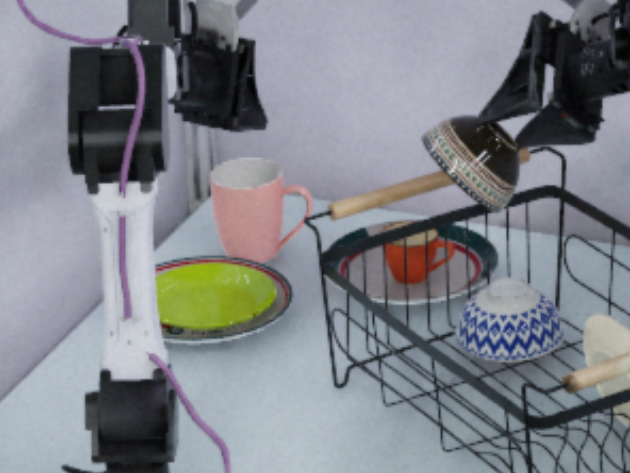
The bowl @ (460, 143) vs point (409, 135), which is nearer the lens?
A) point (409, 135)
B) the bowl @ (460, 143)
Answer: B
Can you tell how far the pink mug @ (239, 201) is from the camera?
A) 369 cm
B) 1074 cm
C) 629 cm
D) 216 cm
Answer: A
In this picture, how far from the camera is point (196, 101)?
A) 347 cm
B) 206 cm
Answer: A
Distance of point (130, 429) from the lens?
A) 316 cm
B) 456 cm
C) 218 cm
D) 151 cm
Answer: A
